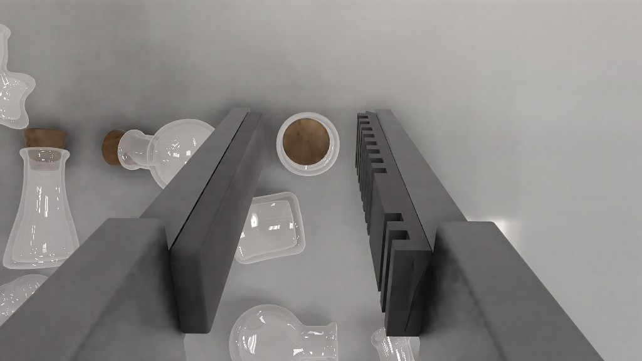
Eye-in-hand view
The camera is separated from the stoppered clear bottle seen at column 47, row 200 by 0.101 m.
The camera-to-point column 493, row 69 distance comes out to 0.110 m.
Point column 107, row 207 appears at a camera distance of 0.111 m.
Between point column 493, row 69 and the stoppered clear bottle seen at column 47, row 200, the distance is 0.113 m.
